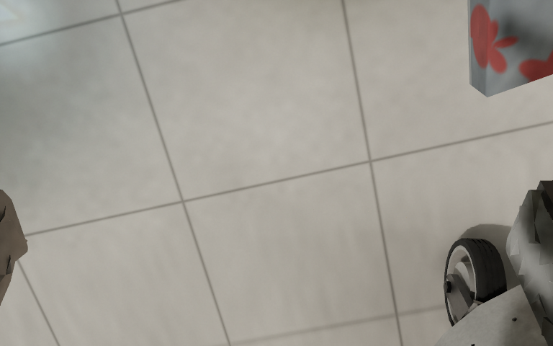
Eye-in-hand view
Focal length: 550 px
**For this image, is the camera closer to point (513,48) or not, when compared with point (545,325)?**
No.

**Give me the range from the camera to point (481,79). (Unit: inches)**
16.3 inches.

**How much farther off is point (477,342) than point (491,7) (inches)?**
15.6 inches.

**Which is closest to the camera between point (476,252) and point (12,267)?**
Point (12,267).

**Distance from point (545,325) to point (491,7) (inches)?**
13.2 inches.

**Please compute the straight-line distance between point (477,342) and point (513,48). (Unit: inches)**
20.2 inches.

